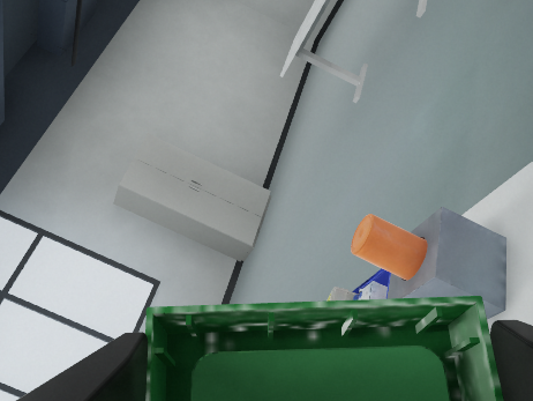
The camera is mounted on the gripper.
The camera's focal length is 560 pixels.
the orange cylinder, width
Give it in meters. Digits only. 0.047
How much distance separates the camera from the orange cylinder? Give it in meters. Digits only. 0.574
Figure out the length of the orange cylinder. Give it in meters. Digits only. 0.077
